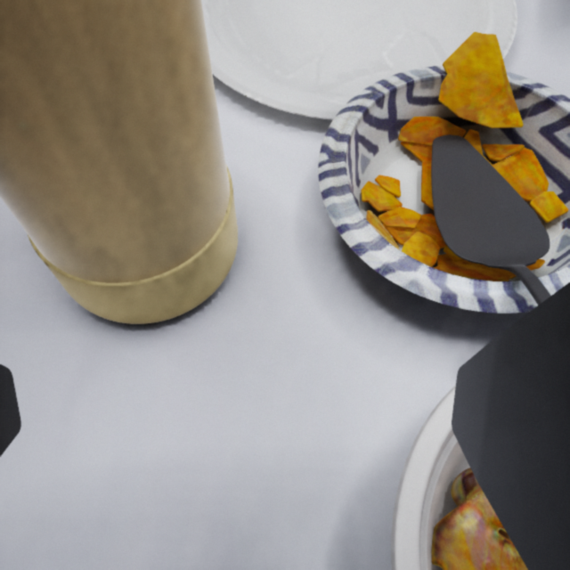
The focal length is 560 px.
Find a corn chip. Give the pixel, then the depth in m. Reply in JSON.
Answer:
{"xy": [484, 75], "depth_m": 0.294}

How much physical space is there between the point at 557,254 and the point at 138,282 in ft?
0.662

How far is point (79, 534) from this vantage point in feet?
0.736

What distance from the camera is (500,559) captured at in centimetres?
18.3

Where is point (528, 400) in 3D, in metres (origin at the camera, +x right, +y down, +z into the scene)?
(0.029, 0.014, 0.067)

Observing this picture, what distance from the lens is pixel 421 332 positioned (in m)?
0.266

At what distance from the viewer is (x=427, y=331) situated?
10.47 inches

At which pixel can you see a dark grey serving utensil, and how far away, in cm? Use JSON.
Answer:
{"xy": [507, 242], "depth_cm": 24.8}

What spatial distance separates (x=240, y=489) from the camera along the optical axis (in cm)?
23.2

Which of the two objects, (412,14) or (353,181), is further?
(412,14)

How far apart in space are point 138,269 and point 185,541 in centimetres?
11.1

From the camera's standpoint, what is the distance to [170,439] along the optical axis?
0.795 ft

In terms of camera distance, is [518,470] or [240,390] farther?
[240,390]

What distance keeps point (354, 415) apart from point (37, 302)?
16.4cm

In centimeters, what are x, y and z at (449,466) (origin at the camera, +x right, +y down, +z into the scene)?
(5.8, 6.4, 19.7)

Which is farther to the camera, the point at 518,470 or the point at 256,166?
the point at 256,166

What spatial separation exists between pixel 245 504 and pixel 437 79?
0.770ft

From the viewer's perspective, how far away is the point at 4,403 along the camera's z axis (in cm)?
9.0

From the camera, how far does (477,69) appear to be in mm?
294
